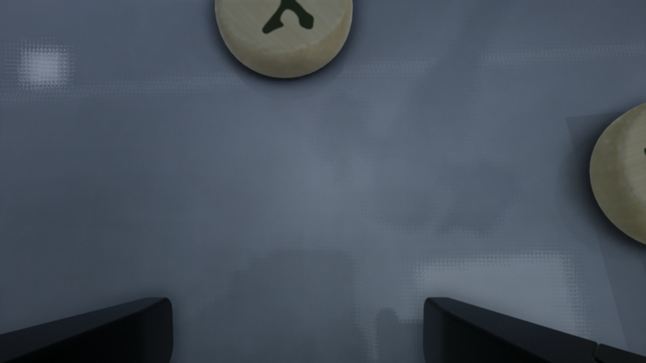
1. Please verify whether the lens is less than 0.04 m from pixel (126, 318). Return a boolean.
False
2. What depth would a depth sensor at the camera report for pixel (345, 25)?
0.128 m
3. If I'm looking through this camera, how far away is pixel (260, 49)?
0.123 m
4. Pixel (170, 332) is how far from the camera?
0.088 m
